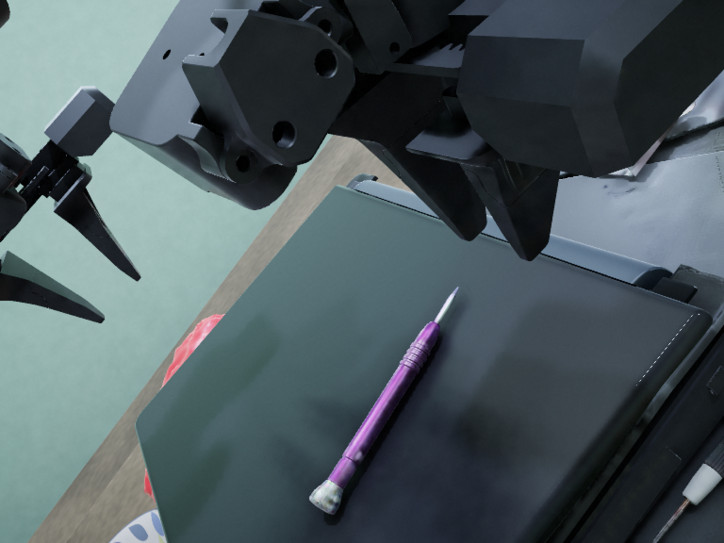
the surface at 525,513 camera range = 27 cm
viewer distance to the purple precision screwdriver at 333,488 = 34 cm
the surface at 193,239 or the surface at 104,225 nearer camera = the surface at 104,225
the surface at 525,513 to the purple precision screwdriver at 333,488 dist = 10 cm
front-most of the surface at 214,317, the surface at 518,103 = the surface at 518,103
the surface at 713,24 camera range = 17 cm
